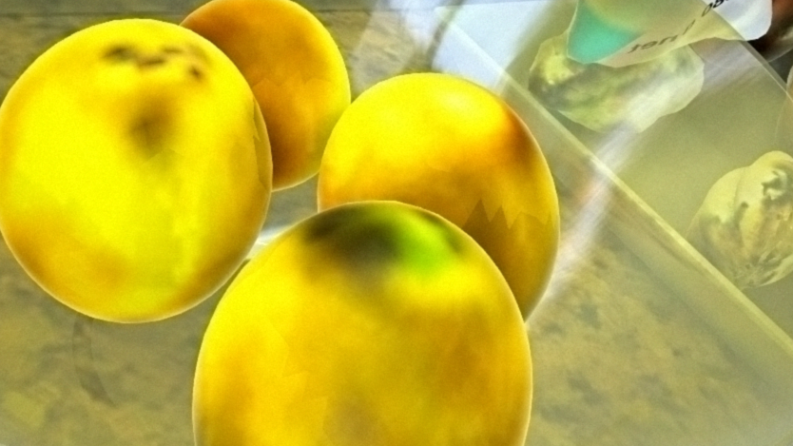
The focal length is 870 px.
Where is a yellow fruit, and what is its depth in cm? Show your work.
Pixel: (110, 158)
Edges: (64, 39), (197, 304)
Size in the image = sqrt((197 - 64)^2 + (304 - 39)^2) = 297 px
True size ≈ 6.7 cm
Distance = focal length * true size / size in the image = 870 * 6.7 / 297 = 19.6 cm
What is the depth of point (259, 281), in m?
0.18
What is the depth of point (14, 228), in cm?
19.8
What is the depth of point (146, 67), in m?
0.19
